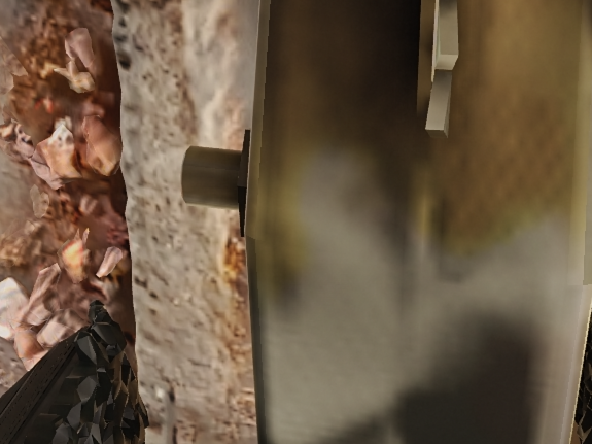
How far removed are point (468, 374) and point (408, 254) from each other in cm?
1.1

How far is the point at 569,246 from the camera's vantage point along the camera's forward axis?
0.078m

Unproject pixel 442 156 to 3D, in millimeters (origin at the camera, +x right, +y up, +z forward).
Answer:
(10, 5, 80)

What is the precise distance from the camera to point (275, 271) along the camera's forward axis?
82 millimetres

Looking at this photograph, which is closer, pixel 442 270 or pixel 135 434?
pixel 442 270

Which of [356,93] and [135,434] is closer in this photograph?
[356,93]

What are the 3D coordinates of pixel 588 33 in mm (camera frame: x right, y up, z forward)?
(20, 13, 79)

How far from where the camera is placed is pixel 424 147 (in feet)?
0.262

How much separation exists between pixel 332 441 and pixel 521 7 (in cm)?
3.5

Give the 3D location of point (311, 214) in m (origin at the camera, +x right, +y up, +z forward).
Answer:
(0.001, 0.001, 0.081)

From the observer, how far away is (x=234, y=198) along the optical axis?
10.8 centimetres

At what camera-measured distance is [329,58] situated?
0.267ft

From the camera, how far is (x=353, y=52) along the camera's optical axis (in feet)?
0.266

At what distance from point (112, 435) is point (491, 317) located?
0.135ft

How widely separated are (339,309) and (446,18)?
2.4 cm

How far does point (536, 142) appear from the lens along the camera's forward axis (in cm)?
7.9

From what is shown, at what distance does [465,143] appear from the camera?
8.0 cm

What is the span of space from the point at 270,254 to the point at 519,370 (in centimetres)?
2.0

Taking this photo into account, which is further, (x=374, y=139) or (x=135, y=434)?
(x=135, y=434)

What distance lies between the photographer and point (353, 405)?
0.087 metres
